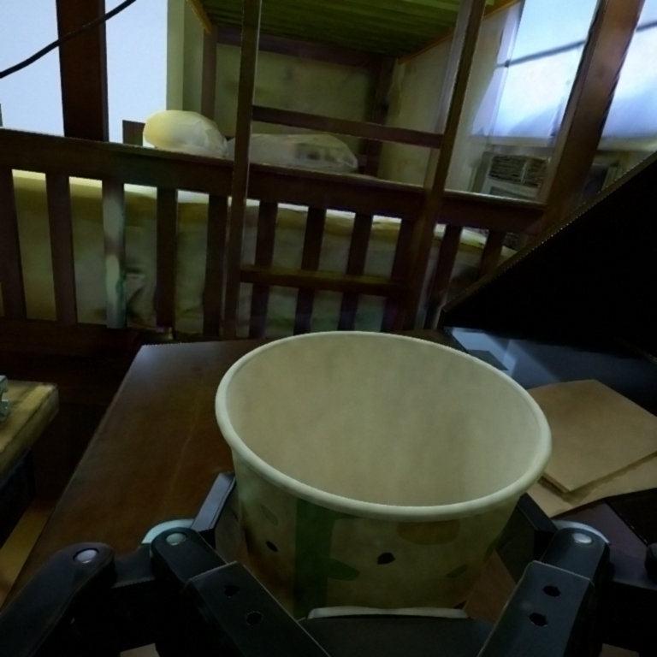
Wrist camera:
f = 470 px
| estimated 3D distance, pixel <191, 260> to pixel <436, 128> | 57.2 cm |
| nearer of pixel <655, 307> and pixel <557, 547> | pixel <557, 547> |
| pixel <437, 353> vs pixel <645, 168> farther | pixel <645, 168> |
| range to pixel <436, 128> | 91.1 cm |
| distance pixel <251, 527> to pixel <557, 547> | 7.3 cm |
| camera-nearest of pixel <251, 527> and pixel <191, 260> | pixel <251, 527> |
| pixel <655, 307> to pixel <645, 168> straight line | 17.2 cm |
